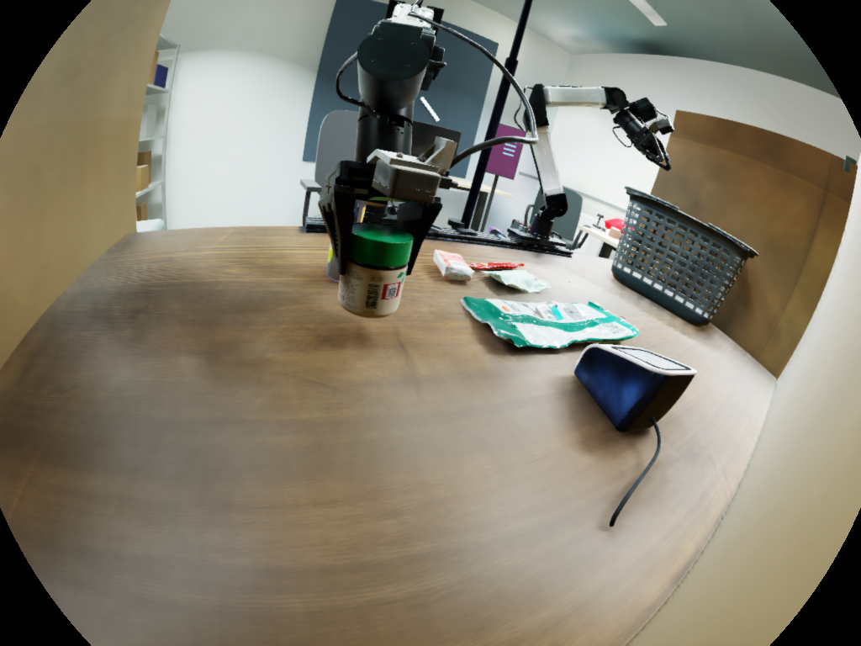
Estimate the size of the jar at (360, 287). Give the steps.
True size ≈ 6.4 cm
Edge pixels: (338, 285), (401, 292)
Apparent size = sqrt((401 - 338)^2 + (292 - 285)^2) = 63 px
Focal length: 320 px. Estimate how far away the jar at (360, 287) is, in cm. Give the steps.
Distance = focal length * true size / apparent size = 320 * 6.4 / 63 = 32.5 cm
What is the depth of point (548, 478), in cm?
23.2
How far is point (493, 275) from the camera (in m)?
0.565
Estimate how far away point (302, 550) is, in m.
0.147
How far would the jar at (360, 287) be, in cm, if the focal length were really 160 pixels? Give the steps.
Distance = focal length * true size / apparent size = 160 * 6.4 / 63 = 16.3 cm
